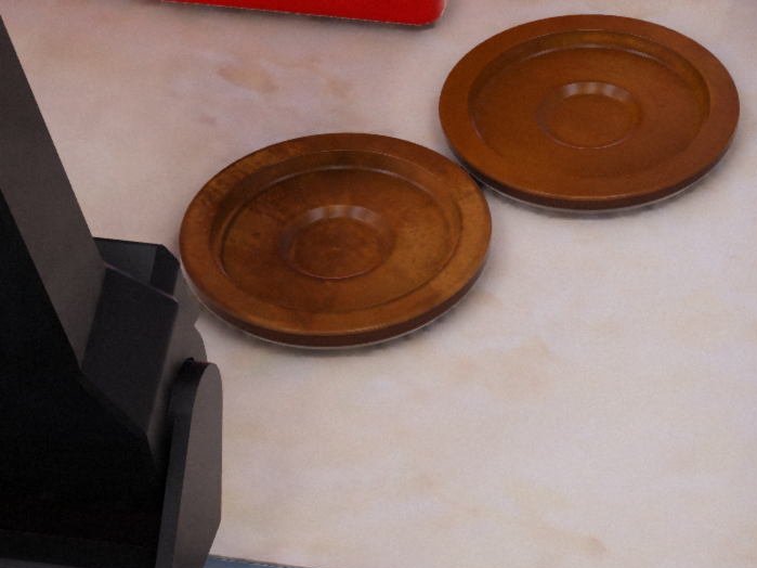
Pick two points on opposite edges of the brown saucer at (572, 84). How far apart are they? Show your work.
True span ≈ 11.2 cm
Edges: (438, 113), (739, 113)
Span in pixels = 739 - 438 = 301 px
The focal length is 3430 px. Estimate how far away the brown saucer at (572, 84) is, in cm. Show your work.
Depth = focal length × true span / span in pixels = 3430 × 11.2 / 301 = 127.6 cm
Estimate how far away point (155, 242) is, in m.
1.251
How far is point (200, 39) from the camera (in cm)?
134.3
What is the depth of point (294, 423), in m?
1.178
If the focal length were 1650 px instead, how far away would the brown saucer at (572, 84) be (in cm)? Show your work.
Depth = focal length × true span / span in pixels = 1650 × 11.2 / 301 = 61.4 cm
